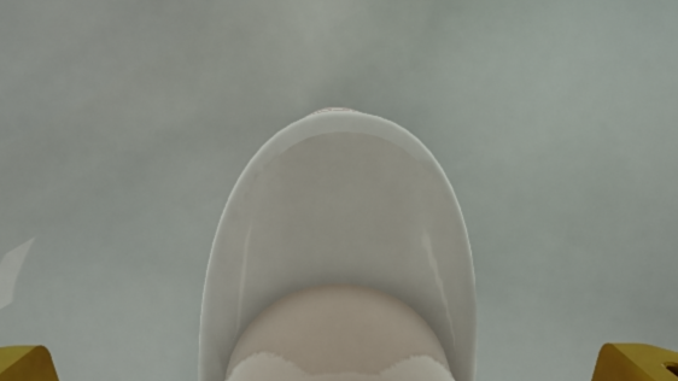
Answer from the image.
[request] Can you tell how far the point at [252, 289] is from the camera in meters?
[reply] around 0.084 meters
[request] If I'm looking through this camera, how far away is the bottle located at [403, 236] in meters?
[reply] around 0.085 meters
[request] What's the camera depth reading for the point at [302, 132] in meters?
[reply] around 0.086 meters
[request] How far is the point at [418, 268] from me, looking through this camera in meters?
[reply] around 0.085 meters
